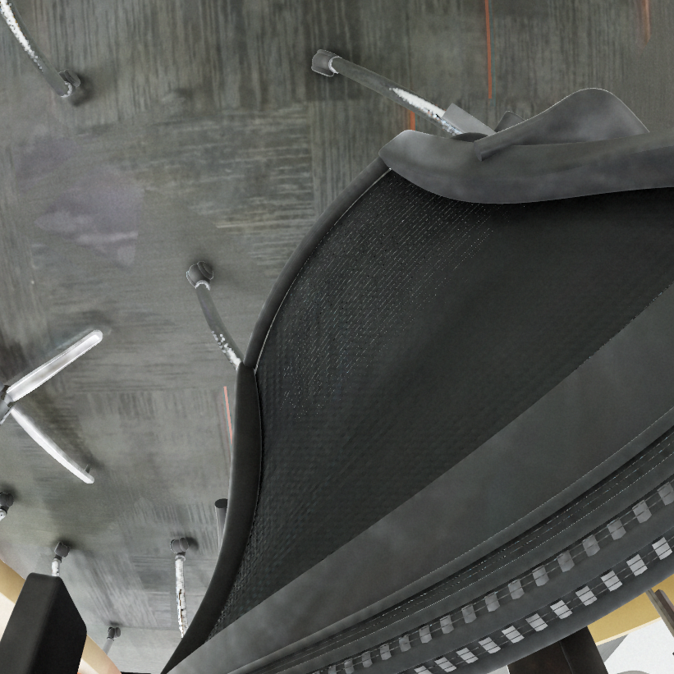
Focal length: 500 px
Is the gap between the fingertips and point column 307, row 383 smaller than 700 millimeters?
Yes.
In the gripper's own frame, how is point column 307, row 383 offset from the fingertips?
Right 28 millimeters; down 144 millimeters; forward 297 millimeters.
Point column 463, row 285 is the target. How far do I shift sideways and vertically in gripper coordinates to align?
Right 106 millimeters; down 11 millimeters.
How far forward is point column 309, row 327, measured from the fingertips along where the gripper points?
354 millimeters.
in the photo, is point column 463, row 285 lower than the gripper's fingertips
No.
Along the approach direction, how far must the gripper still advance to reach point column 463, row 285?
189 millimeters.
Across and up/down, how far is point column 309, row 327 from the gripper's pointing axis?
Right 33 millimeters; down 117 millimeters.
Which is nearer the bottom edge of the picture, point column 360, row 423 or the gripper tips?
The gripper tips.
